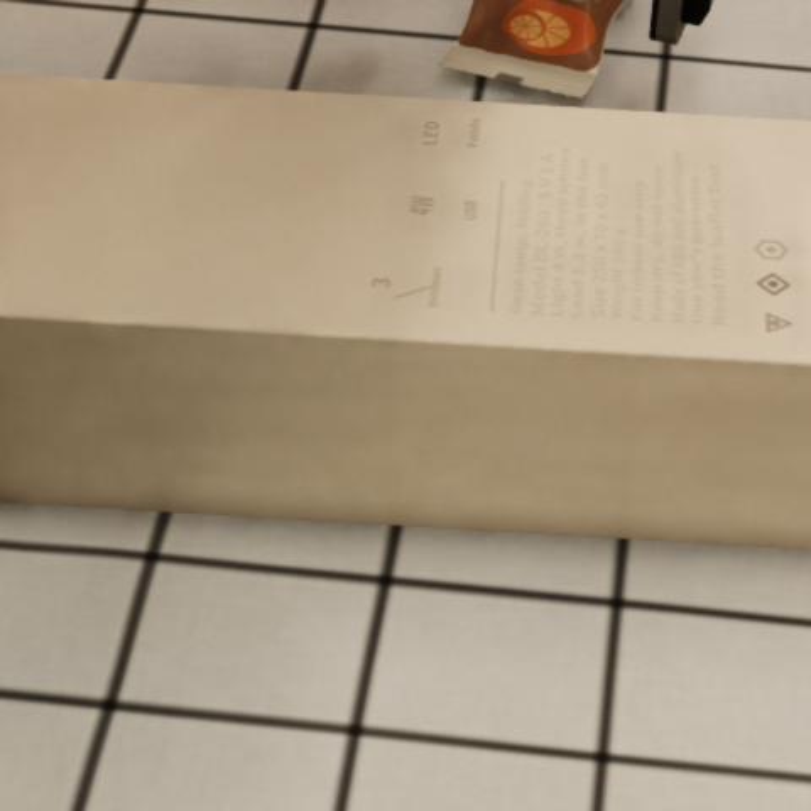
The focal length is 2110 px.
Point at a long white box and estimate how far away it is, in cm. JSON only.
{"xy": [288, 316], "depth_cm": 40.6}
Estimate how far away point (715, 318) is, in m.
0.41
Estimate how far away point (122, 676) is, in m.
0.41
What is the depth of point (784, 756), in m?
0.40
